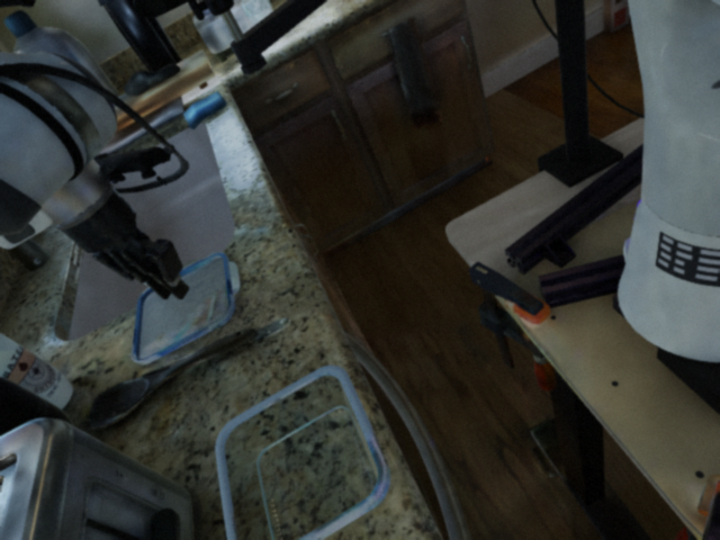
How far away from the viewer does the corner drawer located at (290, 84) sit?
1.55 meters
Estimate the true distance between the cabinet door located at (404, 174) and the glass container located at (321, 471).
1.61 meters
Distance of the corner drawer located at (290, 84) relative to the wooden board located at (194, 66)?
0.31 meters
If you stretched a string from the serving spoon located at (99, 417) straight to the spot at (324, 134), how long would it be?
1.31 meters
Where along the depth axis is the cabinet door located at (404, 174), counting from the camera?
1.94 meters
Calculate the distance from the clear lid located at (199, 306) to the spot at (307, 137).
1.11 meters
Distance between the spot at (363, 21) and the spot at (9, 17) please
1.15 meters
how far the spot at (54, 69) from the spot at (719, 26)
0.47 meters
